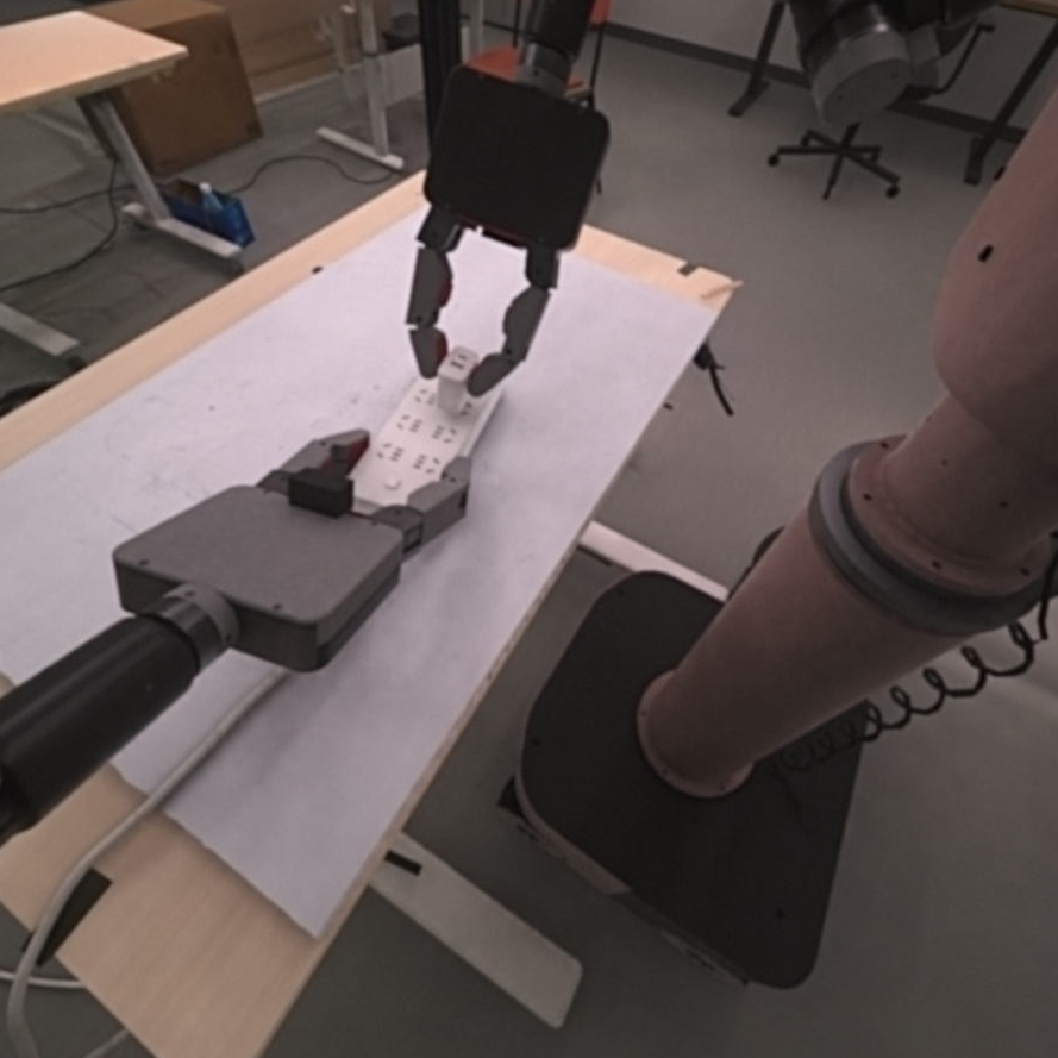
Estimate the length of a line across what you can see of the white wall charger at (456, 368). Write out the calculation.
Real size ≈ 6.8 cm
Edges: (446, 411), (463, 346)
Apparent size = √((463 - 446)² + (411 - 346)²) = 67 px
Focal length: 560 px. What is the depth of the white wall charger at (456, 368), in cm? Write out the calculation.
Depth = focal length · real size / apparent size = 560 · 6.8 / 67 = 56.8 cm
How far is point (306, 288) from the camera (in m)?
0.760
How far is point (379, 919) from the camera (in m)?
0.937
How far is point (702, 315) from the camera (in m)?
0.794
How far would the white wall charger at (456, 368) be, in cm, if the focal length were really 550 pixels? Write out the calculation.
Depth = focal length · real size / apparent size = 550 · 6.8 / 67 = 55.8 cm
